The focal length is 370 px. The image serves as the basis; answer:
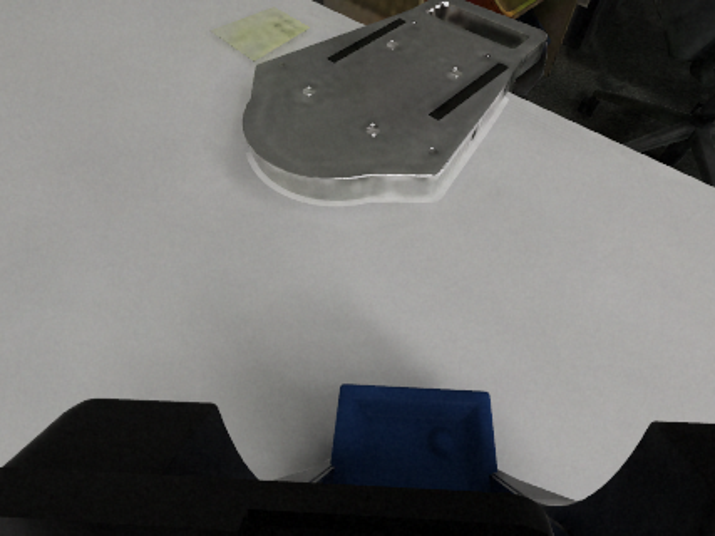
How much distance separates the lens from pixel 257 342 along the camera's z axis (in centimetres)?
20.8

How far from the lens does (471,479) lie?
11.5 cm

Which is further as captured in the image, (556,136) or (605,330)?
(556,136)

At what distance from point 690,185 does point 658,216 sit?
0.045m

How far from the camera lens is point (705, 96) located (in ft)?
4.247

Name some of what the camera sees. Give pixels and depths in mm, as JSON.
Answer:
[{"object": "yellow sticky note", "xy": [282, 25], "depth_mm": 393}, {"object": "grey metal plate", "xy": [320, 143], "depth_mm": 263}, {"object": "chair", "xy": [694, 34], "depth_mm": 800}]

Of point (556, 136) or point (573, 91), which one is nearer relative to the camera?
point (556, 136)

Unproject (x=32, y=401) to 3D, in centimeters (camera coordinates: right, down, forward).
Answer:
(-16.1, 6.6, 19.9)

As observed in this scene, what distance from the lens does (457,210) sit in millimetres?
250

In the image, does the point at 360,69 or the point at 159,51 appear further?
the point at 159,51

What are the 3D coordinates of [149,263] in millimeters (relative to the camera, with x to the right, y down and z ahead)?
(-127, -3, 241)

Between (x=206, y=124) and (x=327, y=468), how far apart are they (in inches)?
11.36

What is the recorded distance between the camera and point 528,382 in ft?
0.608

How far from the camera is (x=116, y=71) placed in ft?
1.191

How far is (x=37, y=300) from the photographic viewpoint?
23.2cm

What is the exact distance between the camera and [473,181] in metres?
0.263

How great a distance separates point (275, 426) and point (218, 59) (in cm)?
34.3

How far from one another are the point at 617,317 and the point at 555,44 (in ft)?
4.950
